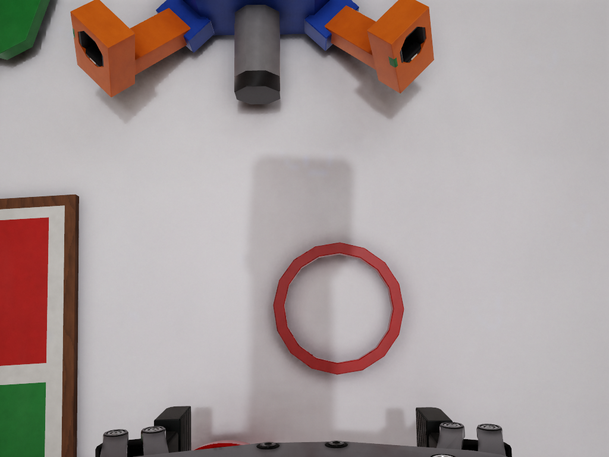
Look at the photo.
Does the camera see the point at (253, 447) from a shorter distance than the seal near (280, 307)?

Yes

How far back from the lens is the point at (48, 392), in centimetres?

About 24.1 cm

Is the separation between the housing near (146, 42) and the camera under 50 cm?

Yes

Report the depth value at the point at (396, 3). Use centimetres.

About 22.3 cm

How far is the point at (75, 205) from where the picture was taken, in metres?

About 0.255 m

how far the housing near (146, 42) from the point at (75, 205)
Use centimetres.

About 7.9 cm

